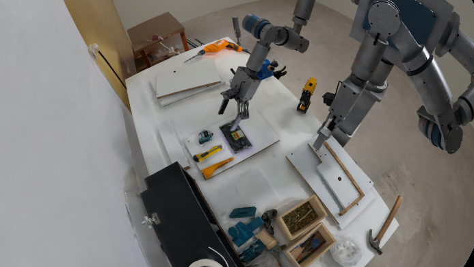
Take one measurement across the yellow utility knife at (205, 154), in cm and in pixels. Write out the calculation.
Actual span ≈ 14.8 cm
Edges: (193, 160), (224, 147)
Apparent span = √((224 - 193)² + (160 - 147)²) = 34 px
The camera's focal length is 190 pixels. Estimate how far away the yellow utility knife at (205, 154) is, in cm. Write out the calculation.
Distance = focal length × actual span / apparent span = 190 × 14.8 / 34 = 82.7 cm
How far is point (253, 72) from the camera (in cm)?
56.0
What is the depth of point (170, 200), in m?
0.56
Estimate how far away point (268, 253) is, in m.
0.58
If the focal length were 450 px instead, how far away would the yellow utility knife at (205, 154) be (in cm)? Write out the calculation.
Distance = focal length × actual span / apparent span = 450 × 14.8 / 34 = 195.9 cm
